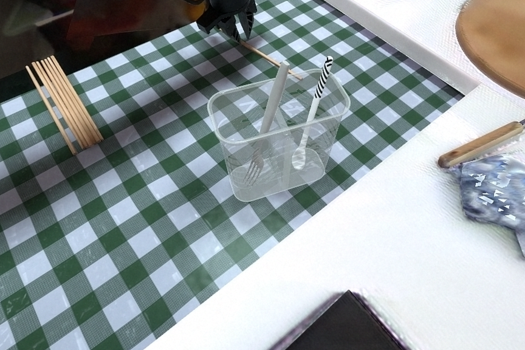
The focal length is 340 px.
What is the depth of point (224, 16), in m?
0.561
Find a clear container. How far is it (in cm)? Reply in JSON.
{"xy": [284, 175], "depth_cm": 45.9}
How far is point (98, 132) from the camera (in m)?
0.544
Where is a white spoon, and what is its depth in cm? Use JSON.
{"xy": [320, 85], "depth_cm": 42.4}
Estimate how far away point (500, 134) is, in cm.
46.6
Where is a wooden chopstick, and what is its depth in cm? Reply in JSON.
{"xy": [59, 68], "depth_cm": 61.9}
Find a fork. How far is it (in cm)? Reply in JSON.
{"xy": [285, 65], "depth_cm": 35.9}
